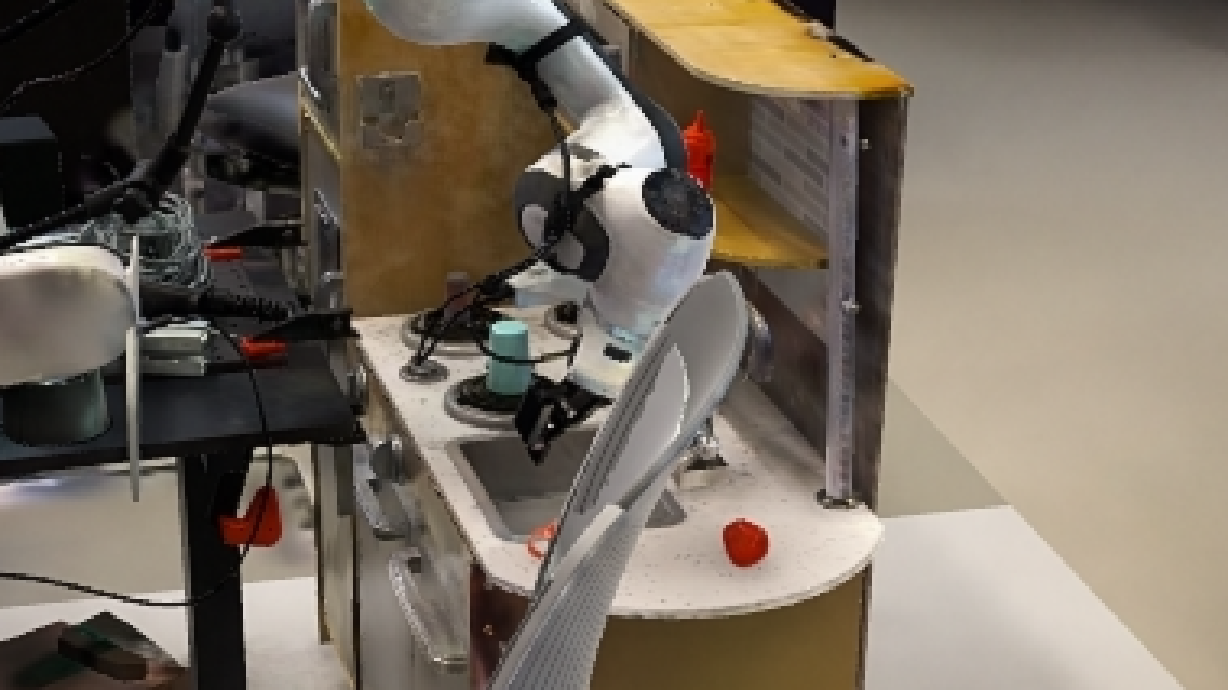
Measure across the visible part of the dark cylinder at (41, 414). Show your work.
Real size: about 9.2 cm
Opposite edges: (0, 422), (106, 403)
Size in the image = sqrt((106 - 0)^2 + (422 - 403)^2) = 108 px
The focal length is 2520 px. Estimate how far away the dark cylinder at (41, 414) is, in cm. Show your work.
Depth = focal length * real size / size in the image = 2520 * 9.2 / 108 = 214.7 cm
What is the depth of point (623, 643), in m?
2.394
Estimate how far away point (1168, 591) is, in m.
3.516
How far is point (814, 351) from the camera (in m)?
2.525
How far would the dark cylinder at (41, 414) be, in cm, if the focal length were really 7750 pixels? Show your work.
Depth = focal length * real size / size in the image = 7750 * 9.2 / 108 = 660.2 cm
